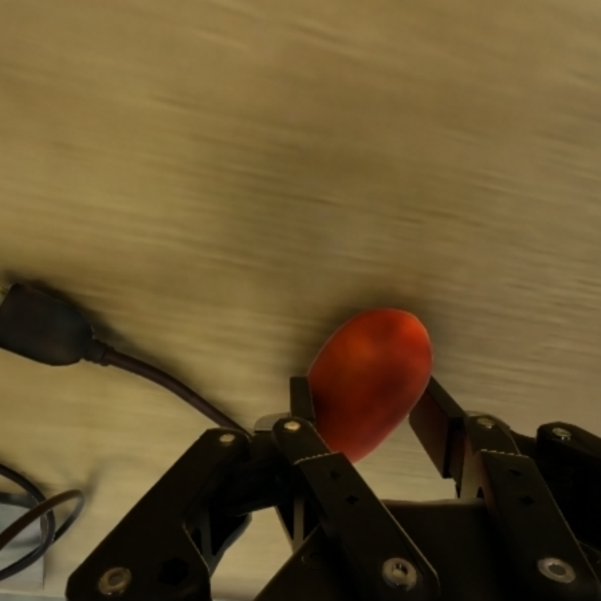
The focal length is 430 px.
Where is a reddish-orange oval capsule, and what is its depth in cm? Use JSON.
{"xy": [346, 369], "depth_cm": 13.8}
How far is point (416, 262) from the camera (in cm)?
13.3
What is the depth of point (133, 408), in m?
0.20
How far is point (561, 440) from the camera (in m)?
0.12
